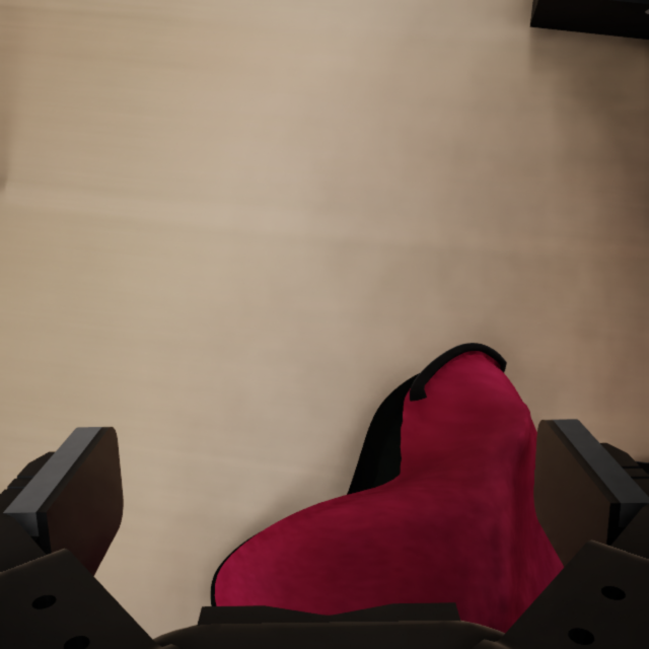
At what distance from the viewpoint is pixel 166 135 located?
0.33m

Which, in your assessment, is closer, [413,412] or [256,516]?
[413,412]

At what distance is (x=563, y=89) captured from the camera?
1.054 feet

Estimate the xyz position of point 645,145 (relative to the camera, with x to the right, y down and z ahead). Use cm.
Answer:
(14.0, -7.8, 31.1)

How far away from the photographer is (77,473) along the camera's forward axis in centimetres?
12.2

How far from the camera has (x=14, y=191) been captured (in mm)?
324

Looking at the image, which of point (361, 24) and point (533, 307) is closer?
point (533, 307)

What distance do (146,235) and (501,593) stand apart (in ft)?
0.71

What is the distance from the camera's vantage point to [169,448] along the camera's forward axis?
0.29 m

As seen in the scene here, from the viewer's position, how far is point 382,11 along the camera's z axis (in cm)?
33.8

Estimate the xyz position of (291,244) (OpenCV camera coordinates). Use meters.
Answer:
(-0.014, -0.034, 0.309)

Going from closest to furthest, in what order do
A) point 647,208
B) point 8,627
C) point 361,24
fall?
point 8,627
point 647,208
point 361,24

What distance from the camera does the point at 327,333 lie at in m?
0.30

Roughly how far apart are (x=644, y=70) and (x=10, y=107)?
292 millimetres

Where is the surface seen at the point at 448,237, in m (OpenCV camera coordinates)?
(0.053, -0.037, 0.305)

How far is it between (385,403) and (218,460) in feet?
0.23

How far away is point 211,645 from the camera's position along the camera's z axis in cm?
7.9

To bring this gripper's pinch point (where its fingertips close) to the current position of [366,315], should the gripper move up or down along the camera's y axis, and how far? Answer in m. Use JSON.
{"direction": "up", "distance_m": 0.031}

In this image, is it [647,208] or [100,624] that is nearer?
[100,624]

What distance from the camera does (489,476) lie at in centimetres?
17.8

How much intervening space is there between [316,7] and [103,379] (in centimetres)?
20.0

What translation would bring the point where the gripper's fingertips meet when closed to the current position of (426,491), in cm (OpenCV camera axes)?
(2.6, 1.7, 3.8)

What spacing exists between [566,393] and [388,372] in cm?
7.1

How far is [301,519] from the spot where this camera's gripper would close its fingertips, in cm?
9.5

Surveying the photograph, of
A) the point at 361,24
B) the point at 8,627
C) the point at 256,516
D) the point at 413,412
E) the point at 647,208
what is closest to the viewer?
the point at 8,627

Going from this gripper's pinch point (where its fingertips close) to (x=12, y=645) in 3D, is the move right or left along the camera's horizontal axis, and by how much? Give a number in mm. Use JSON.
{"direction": "left", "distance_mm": 32}

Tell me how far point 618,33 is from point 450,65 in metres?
0.08
